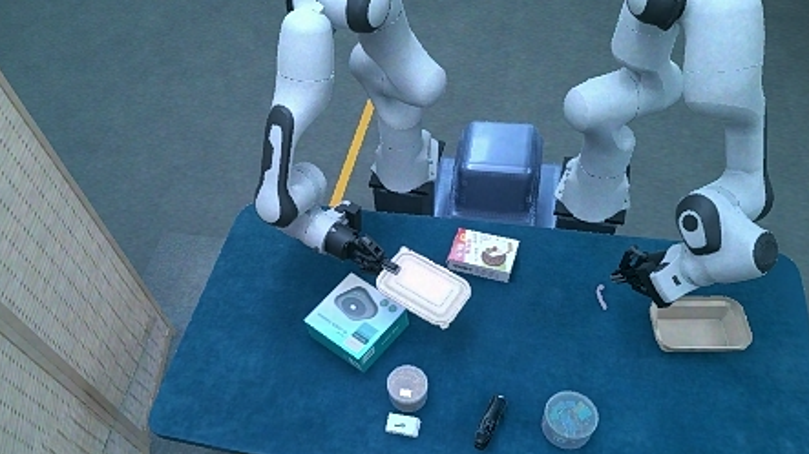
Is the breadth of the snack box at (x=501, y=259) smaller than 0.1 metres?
No
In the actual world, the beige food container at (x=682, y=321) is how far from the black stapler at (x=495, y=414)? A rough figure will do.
My estimate is 0.5 metres.
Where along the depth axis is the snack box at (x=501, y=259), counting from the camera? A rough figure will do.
1.5 metres from the camera.
